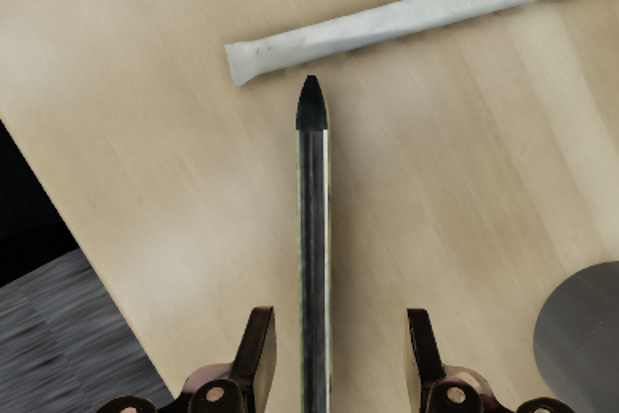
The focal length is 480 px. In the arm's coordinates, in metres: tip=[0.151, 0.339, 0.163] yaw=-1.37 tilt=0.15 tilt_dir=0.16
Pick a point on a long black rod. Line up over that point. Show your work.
Long black rod: pixel (312, 92)
Where the gripper would land: (340, 244)
Error right in the picture ≈ -0.012 m
Error up in the picture ≈ 0.082 m
Picture right, in the arm's axes = (cos(yaw), sin(yaw)) = (cos(-1.37), sin(-1.37)) = (0.199, -0.980)
Picture up, in the arm's axes = (-sin(yaw), cos(yaw)) = (0.980, 0.199)
Move = error right × picture right + error up × picture up = -0.012 × (0.199, -0.980) + 0.082 × (0.980, 0.199) = (0.078, 0.028) m
Target = tip + move = (0.151, 0.339) + (0.078, 0.028) = (0.229, 0.367) m
Length of the move = √(0.078² + 0.028²) = 0.083 m
Lined up already (within 0.02 m)? 0.083 ≥ 0.02, so no
